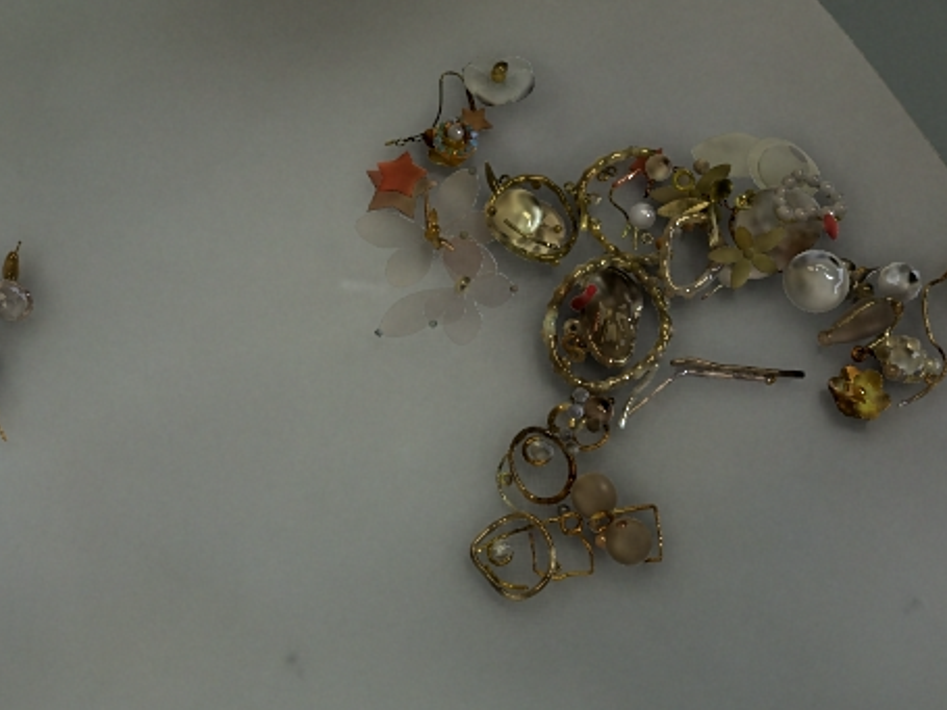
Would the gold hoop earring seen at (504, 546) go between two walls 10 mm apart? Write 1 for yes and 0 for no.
0
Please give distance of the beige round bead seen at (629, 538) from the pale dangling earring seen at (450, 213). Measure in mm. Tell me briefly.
About 99 mm apart.
